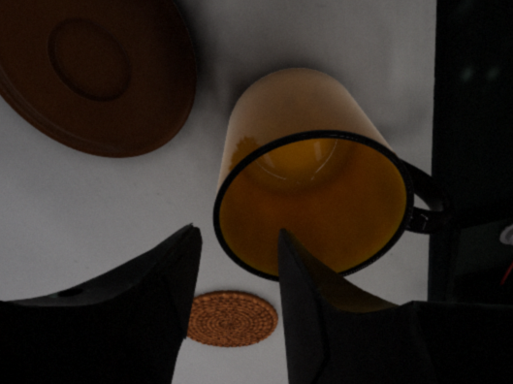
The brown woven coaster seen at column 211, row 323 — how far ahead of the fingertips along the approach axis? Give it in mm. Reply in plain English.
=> In the gripper's forward direction, the gap from the tips to the brown woven coaster seen at column 211, row 323 measures 25 mm.
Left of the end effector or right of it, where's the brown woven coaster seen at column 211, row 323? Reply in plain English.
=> Relative to the end effector, the brown woven coaster seen at column 211, row 323 falls on the left.
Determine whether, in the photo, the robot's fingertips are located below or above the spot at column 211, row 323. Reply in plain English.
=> The robot's fingertips appear above the spot at column 211, row 323 in the photo.
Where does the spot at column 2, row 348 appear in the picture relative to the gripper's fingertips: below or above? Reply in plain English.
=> In the picture, the spot at column 2, row 348 is below the gripper's fingertips.
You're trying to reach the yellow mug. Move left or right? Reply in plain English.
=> The yellow mug lies to the gripper's right.
